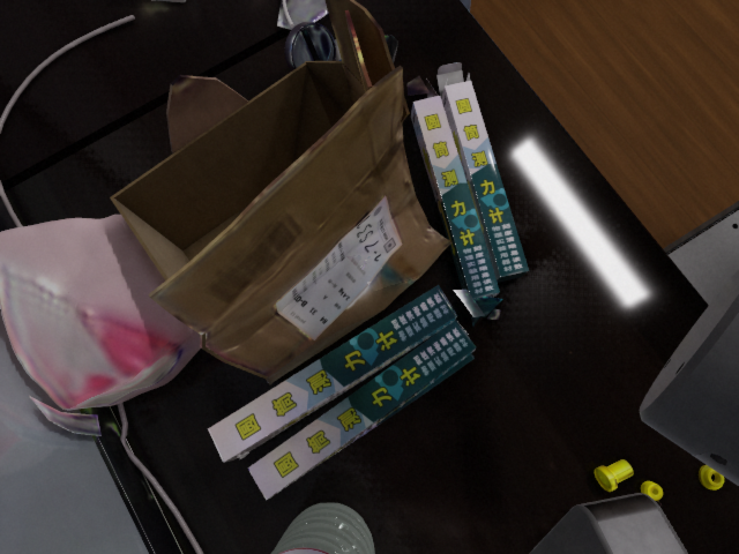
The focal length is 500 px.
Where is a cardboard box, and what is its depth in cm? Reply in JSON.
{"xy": [305, 254], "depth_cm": 36.6}
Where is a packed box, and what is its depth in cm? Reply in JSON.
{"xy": [293, 463], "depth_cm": 42.1}
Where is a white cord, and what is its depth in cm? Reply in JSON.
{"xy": [136, 463], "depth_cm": 47.7}
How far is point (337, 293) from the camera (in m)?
0.432
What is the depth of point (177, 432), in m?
0.489
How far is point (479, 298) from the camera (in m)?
0.486
